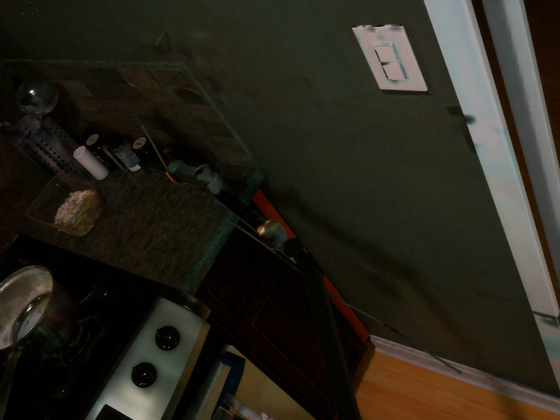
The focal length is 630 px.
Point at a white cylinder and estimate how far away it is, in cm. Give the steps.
Position in the image: (85, 162)
Edge pixels: (76, 148), (104, 177)
Size in pixels = √((104 − 76)² + (177 − 148)²) = 40 px
True size ≈ 9.6 cm
Distance from the camera = focal length × true size / size in pixels = 630 × 9.6 / 40 = 151.2 cm
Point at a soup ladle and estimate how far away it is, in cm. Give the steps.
Position in the image: (30, 103)
Edge pixels: (22, 83), (51, 110)
Size in pixels = √((51 − 22)² + (110 − 83)²) = 40 px
True size ≈ 8.3 cm
Distance from the camera = focal length × true size / size in pixels = 630 × 8.3 / 40 = 130.7 cm
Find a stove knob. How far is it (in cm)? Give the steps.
Position in the image: (141, 380)
Edge pixels: (131, 375), (156, 375)
Size in pixels = 156 − 131 = 25 px
True size ≈ 4.6 cm
Distance from the camera = focal length × true size / size in pixels = 630 × 4.6 / 25 = 115.9 cm
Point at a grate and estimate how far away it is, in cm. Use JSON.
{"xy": [82, 361], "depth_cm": 118.2}
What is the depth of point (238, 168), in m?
1.362
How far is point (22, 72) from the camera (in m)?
1.524
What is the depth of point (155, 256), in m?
1.311
